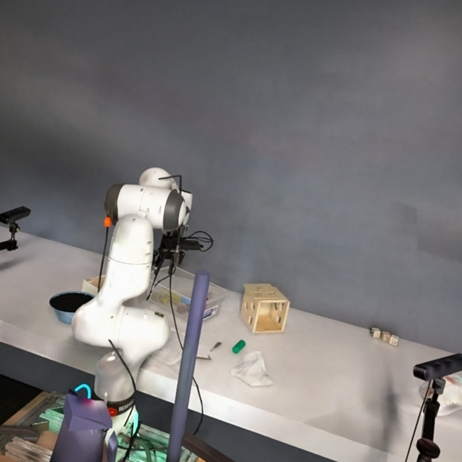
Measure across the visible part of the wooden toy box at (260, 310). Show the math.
Real span ≈ 21.1 cm
Opposite edges: (240, 311), (288, 309)
Span in pixels = √((288 - 240)² + (311 - 309)²) = 48 px
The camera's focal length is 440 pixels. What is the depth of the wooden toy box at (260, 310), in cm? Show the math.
Distance from the camera = focal length · real span / span in pixels = 440 · 21.1 / 48 = 193.4 cm
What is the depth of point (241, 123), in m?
1.93
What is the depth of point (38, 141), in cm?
225.7
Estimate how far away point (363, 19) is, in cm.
170.2
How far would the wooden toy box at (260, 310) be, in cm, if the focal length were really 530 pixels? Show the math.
Distance from the camera = focal length · real span / span in pixels = 530 · 21.1 / 48 = 233.0 cm
